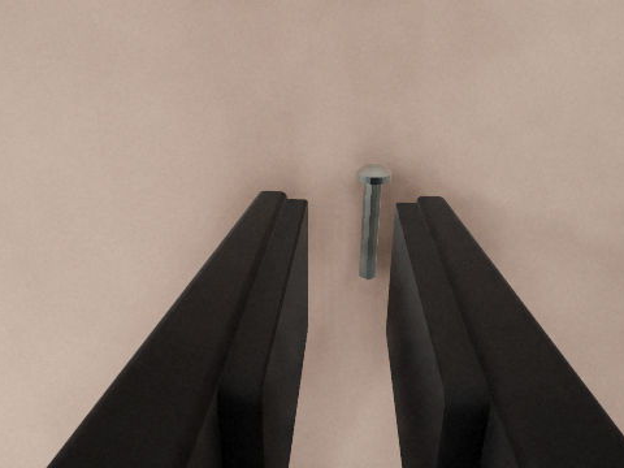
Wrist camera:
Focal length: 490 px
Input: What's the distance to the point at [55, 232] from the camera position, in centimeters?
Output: 8.9 cm
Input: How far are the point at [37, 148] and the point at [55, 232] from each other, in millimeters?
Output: 15 mm
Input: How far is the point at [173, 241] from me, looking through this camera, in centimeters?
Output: 8.8 cm
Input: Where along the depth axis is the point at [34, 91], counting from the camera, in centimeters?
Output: 8.0 cm
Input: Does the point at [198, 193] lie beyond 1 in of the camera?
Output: yes
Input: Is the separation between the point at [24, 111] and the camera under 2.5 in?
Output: no
